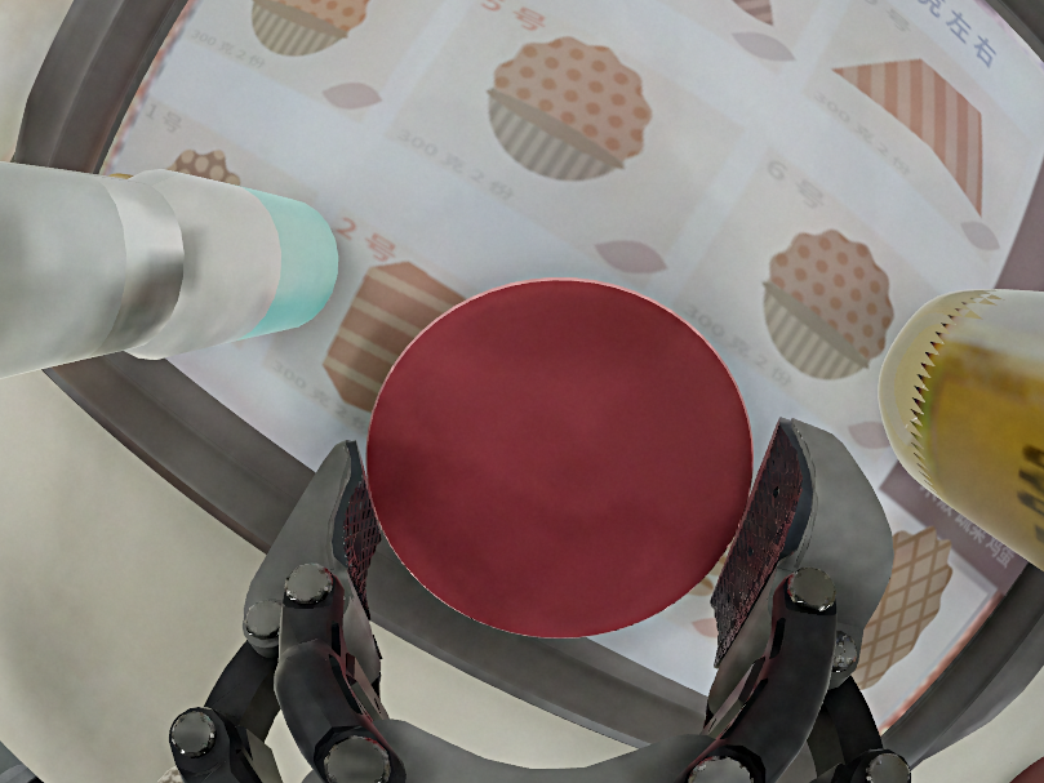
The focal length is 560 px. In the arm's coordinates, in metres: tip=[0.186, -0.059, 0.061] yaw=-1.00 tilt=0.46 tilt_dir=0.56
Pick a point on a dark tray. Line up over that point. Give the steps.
Dark tray: at (103, 35)
Going straight down, the gripper lands at: (561, 429)
Error right in the picture ≈ -0.145 m
Error up in the picture ≈ 0.126 m
Picture right, in the arm's axes = (cos(yaw), sin(yaw)) = (cos(-1.00), sin(-1.00)) = (0.540, -0.841)
Picture up, in the arm's axes = (-sin(yaw), cos(yaw)) = (0.841, 0.540)
Move = error right * picture right + error up * picture up = -0.145 * (0.540, -0.841) + 0.126 * (0.841, 0.540) = (0.028, 0.190) m
New position = tip + move = (0.186, -0.059) + (0.028, 0.190) = (0.214, 0.131) m
Distance to move = sqrt(0.028^2 + 0.190^2) = 0.192 m
Lined up already (within 0.02 m)? 0.192 >= 0.02, so no
